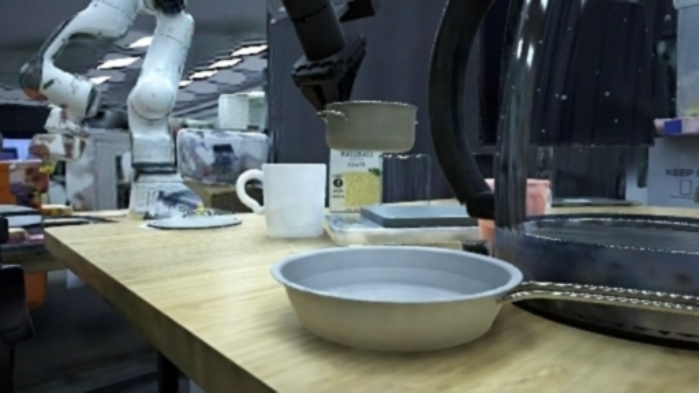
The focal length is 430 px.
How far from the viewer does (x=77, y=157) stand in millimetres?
1065

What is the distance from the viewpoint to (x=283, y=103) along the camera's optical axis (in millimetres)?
2408

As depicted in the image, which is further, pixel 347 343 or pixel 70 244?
pixel 70 244

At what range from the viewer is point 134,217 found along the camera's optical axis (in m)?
1.13

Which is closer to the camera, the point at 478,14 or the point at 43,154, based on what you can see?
the point at 478,14

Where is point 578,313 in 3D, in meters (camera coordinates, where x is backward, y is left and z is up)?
(-0.197, -0.106, -0.054)

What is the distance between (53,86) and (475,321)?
1.17 meters

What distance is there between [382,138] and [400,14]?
148.4cm

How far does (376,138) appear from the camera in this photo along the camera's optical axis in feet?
1.64

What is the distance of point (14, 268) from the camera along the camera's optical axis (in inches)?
6.33

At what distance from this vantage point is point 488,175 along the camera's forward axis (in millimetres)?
1050

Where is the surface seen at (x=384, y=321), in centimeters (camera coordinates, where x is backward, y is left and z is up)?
(-16.5, -1.3, -4.8)

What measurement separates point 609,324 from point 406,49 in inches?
68.03

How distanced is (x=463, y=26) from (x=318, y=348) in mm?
247

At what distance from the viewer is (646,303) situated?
0.16 meters

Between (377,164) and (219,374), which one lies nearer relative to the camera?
(219,374)

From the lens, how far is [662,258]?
177mm
